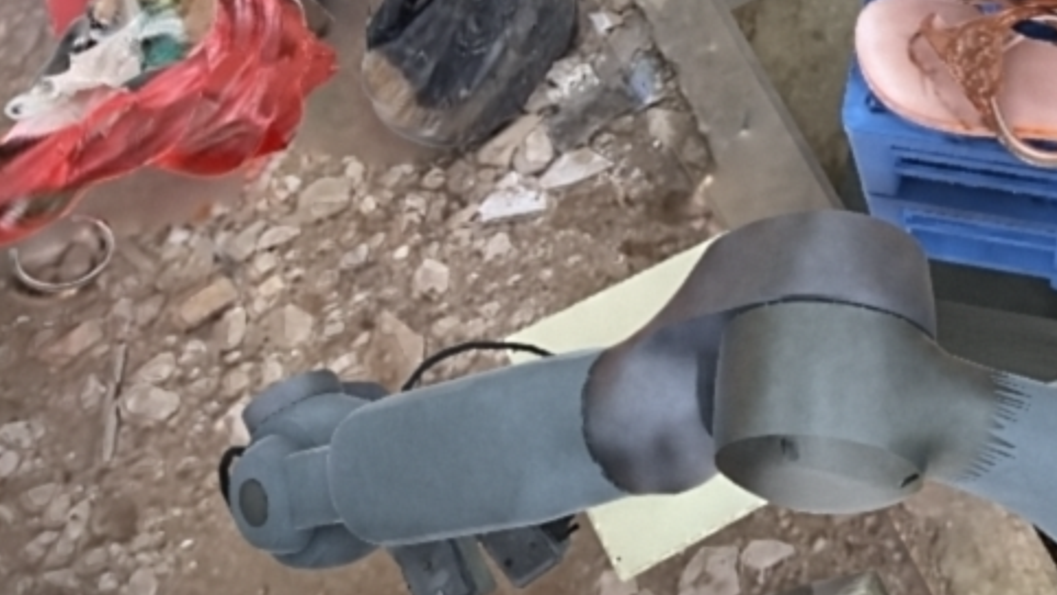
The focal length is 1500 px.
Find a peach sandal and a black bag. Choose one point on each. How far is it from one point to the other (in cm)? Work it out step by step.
Peach sandal: at (900, 60), depth ~ 87.4 cm
Black bag: at (433, 66), depth ~ 118.7 cm
Gap across the image ~ 33.0 cm
Depth gap = 118.7 - 87.4 = 31.3 cm
Distance = sqrt(gap across the image**2 + depth gap**2) = sqrt(33.0**2 + 31.3**2) = 45.5 cm
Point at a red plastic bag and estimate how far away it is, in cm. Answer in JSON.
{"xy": [185, 91], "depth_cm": 114.5}
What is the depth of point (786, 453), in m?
0.584
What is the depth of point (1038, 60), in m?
0.860
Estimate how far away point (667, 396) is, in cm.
65.4
